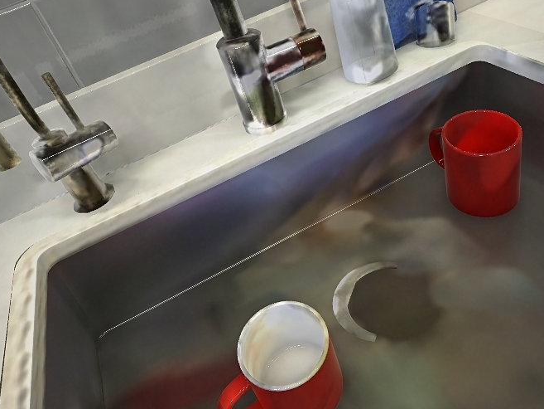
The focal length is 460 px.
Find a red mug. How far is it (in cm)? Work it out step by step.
Pixel: (474, 177)
Endpoints: (472, 215), (476, 110)
Size in the image = √((476 - 472)² + (215 - 110)²) = 105 px
Physical size ≈ 12.7 cm
Distance from the camera = focal length · physical size / size in the image = 460 · 12.7 / 105 = 55.6 cm
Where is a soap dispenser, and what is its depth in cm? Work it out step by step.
Pixel: (366, 5)
Endpoints: (331, 11), (383, 0)
Size in the image = √((383 - 331)² + (11 - 0)²) = 53 px
Physical size ≈ 5.9 cm
Distance from the camera = focal length · physical size / size in the image = 460 · 5.9 / 53 = 51.2 cm
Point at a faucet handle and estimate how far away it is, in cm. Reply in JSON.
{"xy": [308, 43], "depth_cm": 51.1}
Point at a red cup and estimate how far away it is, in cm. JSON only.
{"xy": [297, 338], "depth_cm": 47.3}
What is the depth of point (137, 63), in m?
0.527
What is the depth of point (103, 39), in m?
0.501
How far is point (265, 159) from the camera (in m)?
0.532
